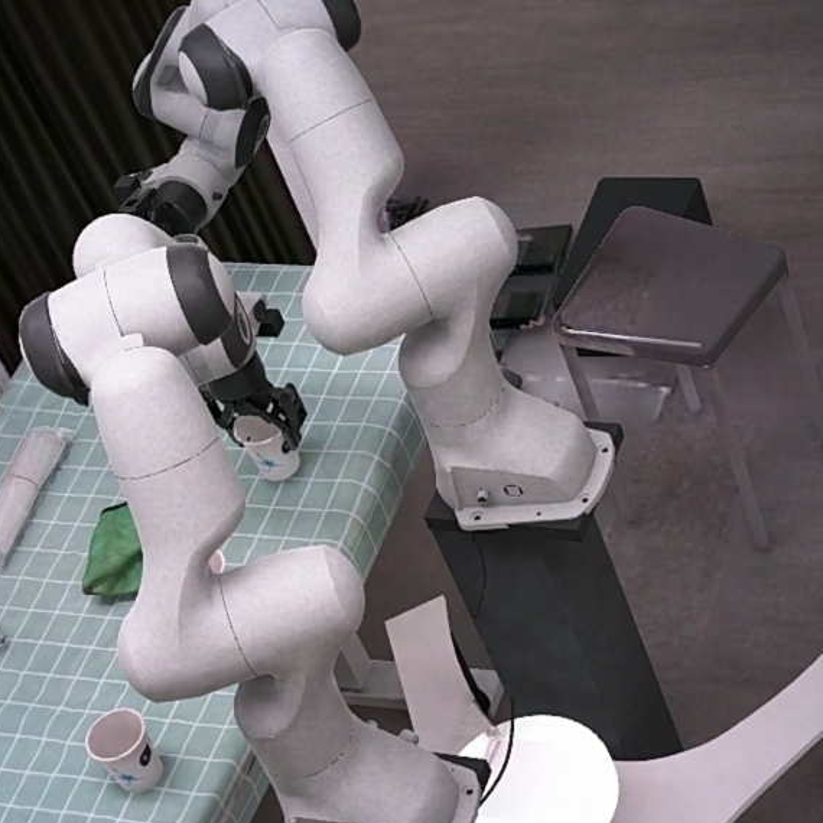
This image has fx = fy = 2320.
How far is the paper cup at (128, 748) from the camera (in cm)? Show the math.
Physical span ≈ 10.1 cm
Opposite edges: (98, 718), (159, 779)
Span in the image = √((159 − 98)² + (779 − 718)²) = 86 px
Depth = focal length × physical span / span in the image = 2320 × 10.1 / 86 = 272.5 cm
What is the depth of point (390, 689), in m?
3.540
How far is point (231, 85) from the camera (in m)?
2.624
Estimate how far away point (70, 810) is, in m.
2.710
